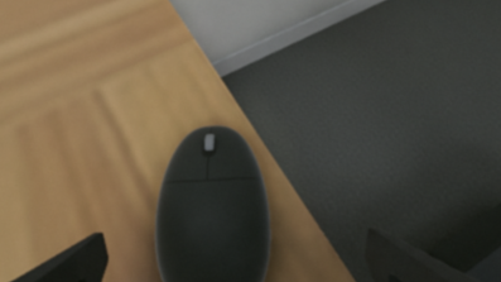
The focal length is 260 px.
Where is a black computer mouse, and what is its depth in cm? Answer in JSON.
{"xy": [226, 243], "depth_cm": 13.4}
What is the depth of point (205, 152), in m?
0.17
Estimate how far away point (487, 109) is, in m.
1.01
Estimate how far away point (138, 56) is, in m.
0.26
